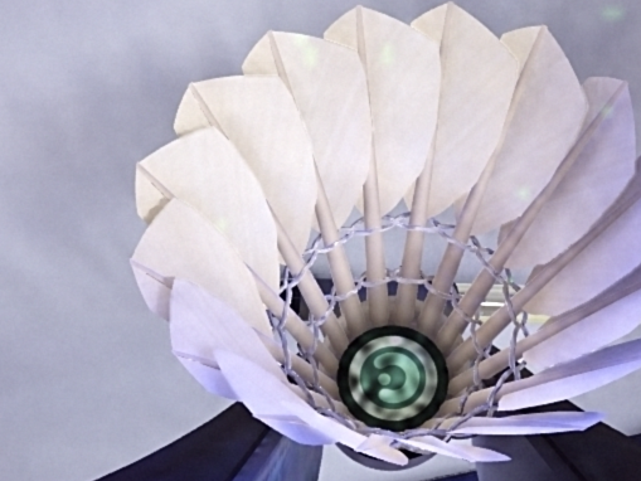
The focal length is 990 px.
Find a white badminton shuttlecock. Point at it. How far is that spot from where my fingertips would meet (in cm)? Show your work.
Where the fingertips would meet: at (394, 358), depth ≈ 17.8 cm
White badminton shuttlecock: at (533, 125), depth ≈ 13.5 cm
Forward = object depth - fingertip depth = 13.5 - 17.8 = -4.3 cm
Right of the fingertips ≈ 1.8 cm
Down from the fingertips ≈ -3.7 cm
Total distance = sqrt(forward^2 + right^2 + down^2) = sqrt((-4.3)^2 + 1.8^2 + (-3.7)^2) = 6.0 cm
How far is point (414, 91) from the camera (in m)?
0.136
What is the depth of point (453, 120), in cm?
14.0
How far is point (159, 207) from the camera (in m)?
0.121
